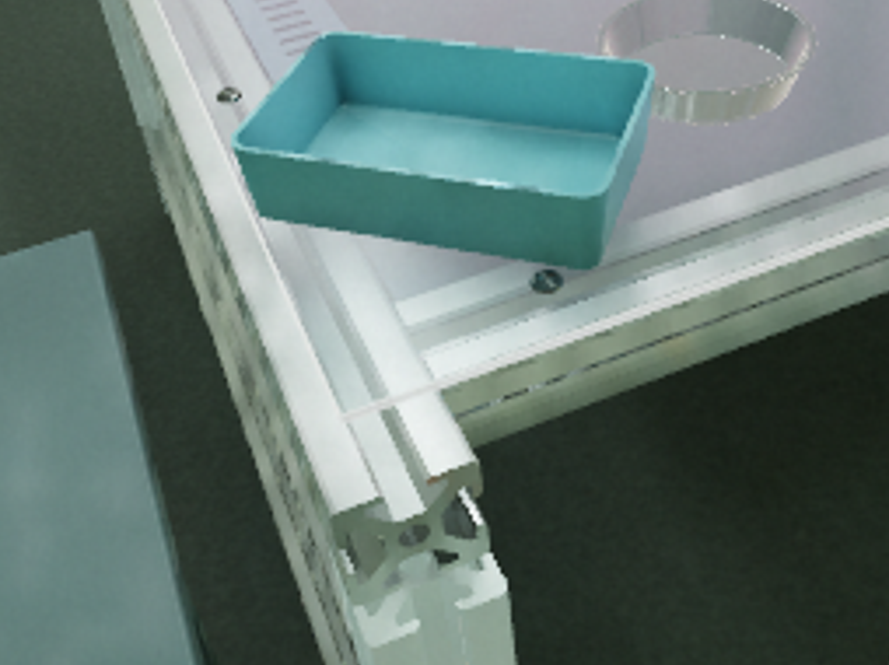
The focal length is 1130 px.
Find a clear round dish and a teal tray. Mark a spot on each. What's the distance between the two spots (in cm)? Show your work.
Clear round dish: pixel (722, 40), depth ≈ 42.7 cm
Teal tray: pixel (341, 166), depth ≈ 33.5 cm
Difference across the image ≈ 14.4 cm
Depth difference = 42.7 - 33.5 = 9.2 cm
Total distance = √(difference across the image² + depth difference²) = √(14.4² + 9.2²) = 17.1 cm
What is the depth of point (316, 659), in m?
1.08
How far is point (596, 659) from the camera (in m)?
1.06
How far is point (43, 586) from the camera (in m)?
0.40
